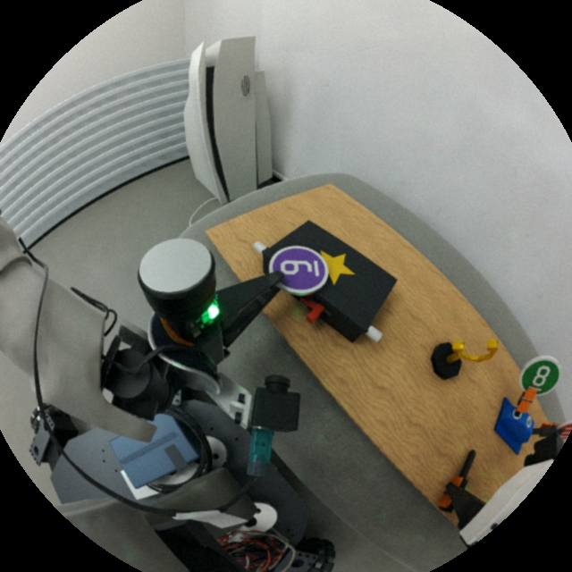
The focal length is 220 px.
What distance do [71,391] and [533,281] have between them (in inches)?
30.70

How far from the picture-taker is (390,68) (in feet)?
1.079

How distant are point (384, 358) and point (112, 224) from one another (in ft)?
3.990

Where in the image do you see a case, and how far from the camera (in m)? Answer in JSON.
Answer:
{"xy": [354, 303], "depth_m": 0.214}

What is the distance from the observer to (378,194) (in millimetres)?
459

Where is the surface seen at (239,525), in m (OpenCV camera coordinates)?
(-0.065, 0.332, 0.169)

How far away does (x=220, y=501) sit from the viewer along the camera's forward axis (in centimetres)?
19.0

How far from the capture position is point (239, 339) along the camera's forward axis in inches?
10.87

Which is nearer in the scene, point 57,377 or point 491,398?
point 57,377

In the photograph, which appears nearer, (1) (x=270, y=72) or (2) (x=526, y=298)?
(2) (x=526, y=298)

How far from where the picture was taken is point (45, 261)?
68.0 cm

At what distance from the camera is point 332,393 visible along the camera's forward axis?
0.648 feet

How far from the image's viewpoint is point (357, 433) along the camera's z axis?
0.655 feet

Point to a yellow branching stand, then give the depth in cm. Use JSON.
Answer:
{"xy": [452, 362], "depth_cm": 20.7}

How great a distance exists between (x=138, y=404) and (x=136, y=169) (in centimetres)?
146.9

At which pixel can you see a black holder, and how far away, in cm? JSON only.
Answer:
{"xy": [470, 454], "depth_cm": 14.0}

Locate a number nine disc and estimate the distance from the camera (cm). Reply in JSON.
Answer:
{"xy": [303, 264], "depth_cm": 23.1}

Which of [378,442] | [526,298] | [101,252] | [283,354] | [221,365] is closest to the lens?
[378,442]

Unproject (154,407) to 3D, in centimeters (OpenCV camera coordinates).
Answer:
(-8.9, 8.3, 11.5)

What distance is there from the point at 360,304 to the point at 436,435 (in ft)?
0.603

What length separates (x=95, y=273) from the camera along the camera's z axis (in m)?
0.669
